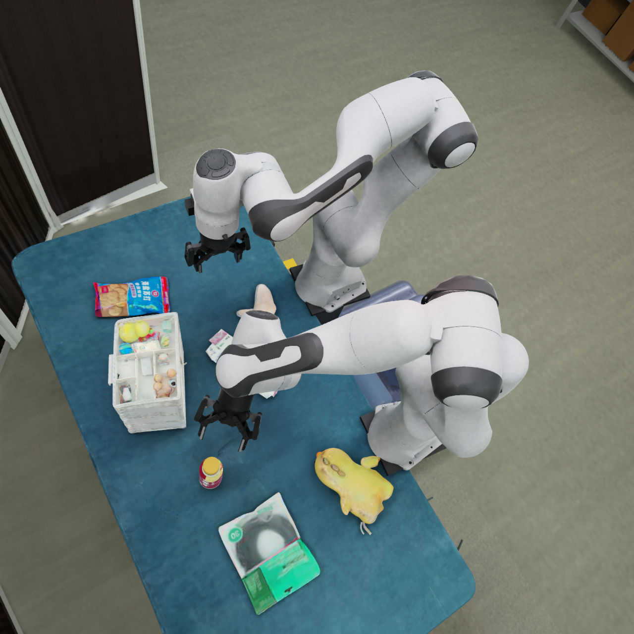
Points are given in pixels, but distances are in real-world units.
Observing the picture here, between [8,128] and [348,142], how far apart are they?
4.663 ft

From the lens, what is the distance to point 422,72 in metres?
1.042

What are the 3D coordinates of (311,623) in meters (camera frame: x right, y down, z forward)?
(-0.013, 0.703, 1.167)

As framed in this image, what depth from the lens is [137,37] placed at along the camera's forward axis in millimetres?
1827

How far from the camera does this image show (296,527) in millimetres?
1251

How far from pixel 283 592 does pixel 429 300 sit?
0.797 m

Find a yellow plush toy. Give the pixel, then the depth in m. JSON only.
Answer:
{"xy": [355, 478], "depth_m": 1.248}

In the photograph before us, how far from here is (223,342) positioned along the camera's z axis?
1.403 m

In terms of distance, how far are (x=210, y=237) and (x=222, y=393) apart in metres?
0.335

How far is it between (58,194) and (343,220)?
151.9 centimetres

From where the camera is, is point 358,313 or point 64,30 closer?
point 358,313

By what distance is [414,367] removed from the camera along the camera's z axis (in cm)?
108.0

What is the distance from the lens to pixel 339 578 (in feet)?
4.001

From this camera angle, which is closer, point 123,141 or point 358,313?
point 358,313

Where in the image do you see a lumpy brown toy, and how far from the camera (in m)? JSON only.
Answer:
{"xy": [163, 384], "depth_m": 1.100}

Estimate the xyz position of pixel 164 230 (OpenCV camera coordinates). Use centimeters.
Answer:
(-46.6, -26.4, 155.1)

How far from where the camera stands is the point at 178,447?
1281mm

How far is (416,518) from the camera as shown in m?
1.318

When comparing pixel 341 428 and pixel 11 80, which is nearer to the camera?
pixel 341 428
